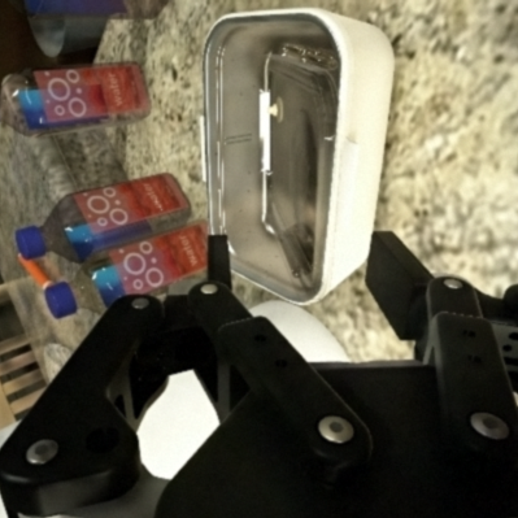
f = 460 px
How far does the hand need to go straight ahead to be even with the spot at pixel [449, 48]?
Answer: It's 12.0 centimeters.
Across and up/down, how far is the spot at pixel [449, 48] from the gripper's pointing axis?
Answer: It's 10.1 centimeters right and 6.7 centimeters up.
